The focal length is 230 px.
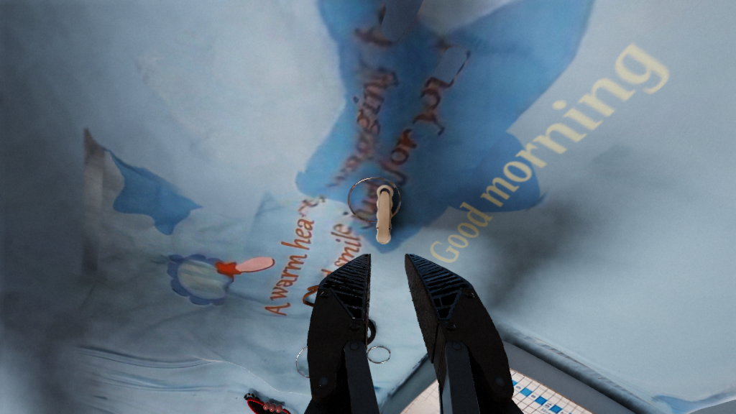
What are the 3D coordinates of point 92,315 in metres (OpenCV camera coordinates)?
(-0.285, 0.112, 0.238)

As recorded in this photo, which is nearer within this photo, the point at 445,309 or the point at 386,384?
the point at 445,309

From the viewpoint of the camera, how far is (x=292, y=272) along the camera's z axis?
0.24 m

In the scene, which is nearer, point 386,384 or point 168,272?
point 168,272

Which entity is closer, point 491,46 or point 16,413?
point 491,46

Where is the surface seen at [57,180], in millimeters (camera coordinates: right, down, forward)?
(-262, -22, 194)

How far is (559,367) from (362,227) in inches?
11.16

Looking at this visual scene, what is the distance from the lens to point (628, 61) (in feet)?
0.39

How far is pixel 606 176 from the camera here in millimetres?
154

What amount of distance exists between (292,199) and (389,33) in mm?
139

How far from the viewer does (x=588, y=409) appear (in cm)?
22.4

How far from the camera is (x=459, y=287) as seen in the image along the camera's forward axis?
0.408ft

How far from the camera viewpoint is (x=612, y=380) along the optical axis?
257mm

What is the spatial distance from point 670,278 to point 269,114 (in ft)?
1.04

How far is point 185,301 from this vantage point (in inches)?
9.65

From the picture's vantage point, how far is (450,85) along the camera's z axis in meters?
0.15

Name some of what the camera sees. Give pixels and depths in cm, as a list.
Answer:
- white hair clip [382, 205]: 19.4 cm

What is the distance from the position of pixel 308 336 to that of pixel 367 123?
0.443ft
